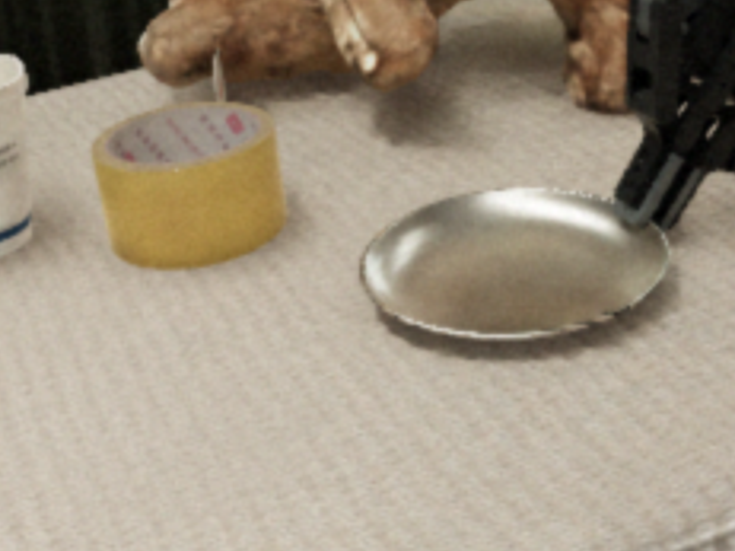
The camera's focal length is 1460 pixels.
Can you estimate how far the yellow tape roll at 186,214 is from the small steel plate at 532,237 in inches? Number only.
6.5

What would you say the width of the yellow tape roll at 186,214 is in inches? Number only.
3.5

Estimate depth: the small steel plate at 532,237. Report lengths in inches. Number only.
27.6

